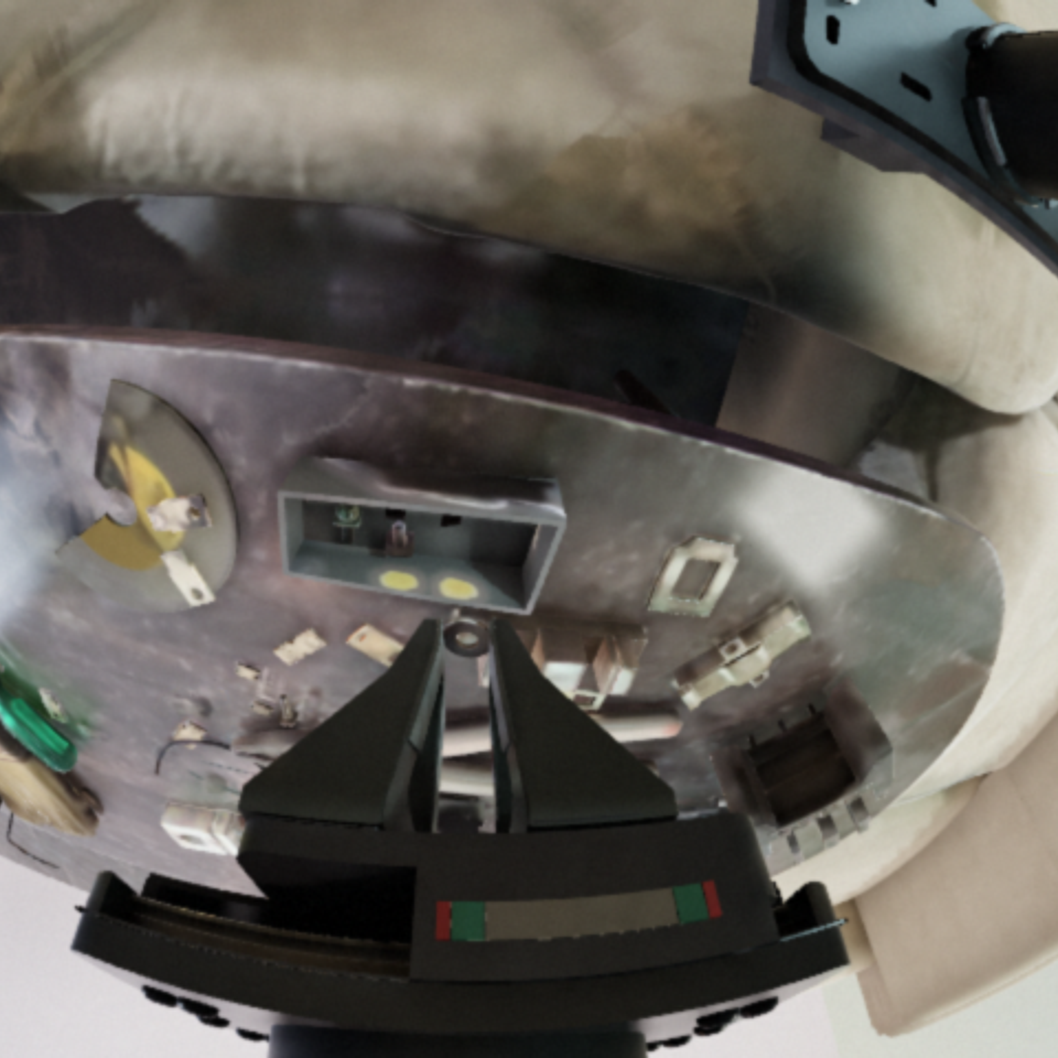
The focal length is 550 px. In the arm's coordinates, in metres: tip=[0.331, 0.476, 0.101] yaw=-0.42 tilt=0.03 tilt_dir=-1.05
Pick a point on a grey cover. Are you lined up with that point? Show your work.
Grey cover: at (481, 554)
Going straight down, the gripper lands at: (465, 537)
Offset right in the image ≈ 0.006 m
Offset up in the image ≈ -0.006 m
Image right, in the arm's axes = (cos(yaw), sin(yaw)) = (cos(-0.42), sin(-0.42)) = (0.913, -0.408)
Image up, in the arm's axes = (-sin(yaw), cos(yaw)) = (0.408, 0.913)
Move = offset right × image right + offset up × image up = 0.006 × (0.913, -0.408) + (-0.006) × (0.408, 0.913) = (0.003, -0.008) m
Goal = tip + move = (0.331, 0.476) + (0.003, -0.008) = (0.334, 0.468) m
Distance to move = √(0.003² + (-0.008)²) = 0.009 m
Lined up (within 0.02 m)? 0.009 < 0.02, so yes
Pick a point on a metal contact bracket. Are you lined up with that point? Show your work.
Metal contact bracket: at (772, 627)
Going straight down, the gripper lands at: (465, 537)
Offset right in the image ≈ 0.130 m
Offset up in the image ≈ -0.045 m
Image right, in the arm's axes = (cos(yaw), sin(yaw)) = (cos(-0.42), sin(-0.42)) = (0.913, -0.408)
Image up, in the arm's axes = (-sin(yaw), cos(yaw)) = (0.408, 0.913)
Move = offset right × image right + offset up × image up = 0.130 × (0.913, -0.408) + (-0.045) × (0.408, 0.913) = (0.100, -0.094) m
Goal = tip + move = (0.331, 0.476) + (0.100, -0.094) = (0.431, 0.382) m
Distance to move = √(0.100² + (-0.094)²) = 0.137 m
Lined up (within 0.02 m)? 0.137 ≥ 0.02, so no
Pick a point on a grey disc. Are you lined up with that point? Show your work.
Grey disc: at (177, 461)
Going straight down, the gripper lands at: (465, 537)
Offset right in the image ≈ -0.097 m
Offset up in the image ≈ 0.032 m
Image right, in the arm's axes = (cos(yaw), sin(yaw)) = (cos(-0.42), sin(-0.42)) = (0.913, -0.408)
Image up, in the arm's axes = (-sin(yaw), cos(yaw)) = (0.408, 0.913)
Move = offset right × image right + offset up × image up = -0.097 × (0.913, -0.408) + 0.032 × (0.408, 0.913) = (-0.076, 0.069) m
Goal = tip + move = (0.331, 0.476) + (-0.076, 0.069) = (0.255, 0.545) m
Distance to move = √((-0.076)² + 0.069²) = 0.103 m
Lined up (within 0.02 m)? 0.103 ≥ 0.02, so no
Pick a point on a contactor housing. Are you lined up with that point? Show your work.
Contactor housing: at (823, 754)
Going straight down, the gripper lands at: (465, 537)
Offset right in the image ≈ 0.189 m
Offset up in the image ≈ -0.127 m
Image right, in the arm's axes = (cos(yaw), sin(yaw)) = (cos(-0.42), sin(-0.42)) = (0.913, -0.408)
Image up, in the arm's axes = (-sin(yaw), cos(yaw)) = (0.408, 0.913)
Move = offset right × image right + offset up × image up = 0.189 × (0.913, -0.408) + (-0.127) × (0.408, 0.913) = (0.121, -0.193) m
Goal = tip + move = (0.331, 0.476) + (0.121, -0.193) = (0.452, 0.283) m
Distance to move = √(0.121² + (-0.193)²) = 0.228 m
Lined up (within 0.02 m)? 0.228 ≥ 0.02, so no
